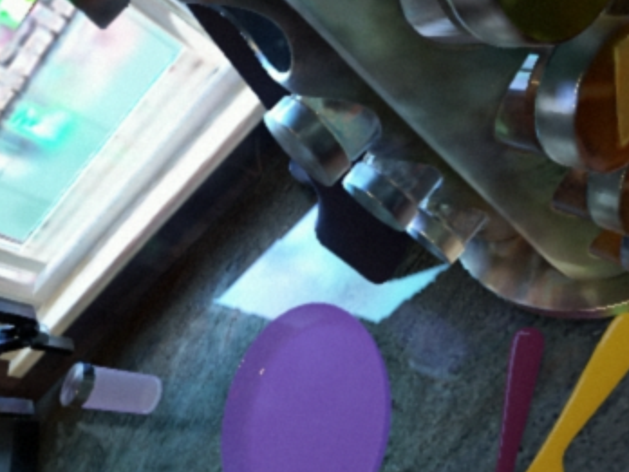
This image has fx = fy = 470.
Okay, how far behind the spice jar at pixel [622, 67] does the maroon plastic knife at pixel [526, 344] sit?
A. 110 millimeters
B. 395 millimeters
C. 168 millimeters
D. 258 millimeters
C. 168 millimeters
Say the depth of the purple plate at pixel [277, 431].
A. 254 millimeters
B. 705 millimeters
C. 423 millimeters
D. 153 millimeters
C. 423 millimeters
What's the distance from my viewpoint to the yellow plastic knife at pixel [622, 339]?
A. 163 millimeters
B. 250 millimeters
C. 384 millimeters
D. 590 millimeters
B. 250 millimeters
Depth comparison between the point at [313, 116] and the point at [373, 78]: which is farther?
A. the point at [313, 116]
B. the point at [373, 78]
A. the point at [313, 116]
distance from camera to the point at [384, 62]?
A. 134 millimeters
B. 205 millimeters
A. 134 millimeters
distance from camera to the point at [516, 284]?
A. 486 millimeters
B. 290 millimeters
B. 290 millimeters
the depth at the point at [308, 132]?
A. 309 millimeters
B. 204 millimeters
B. 204 millimeters
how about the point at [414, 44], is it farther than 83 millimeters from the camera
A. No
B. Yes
B. Yes
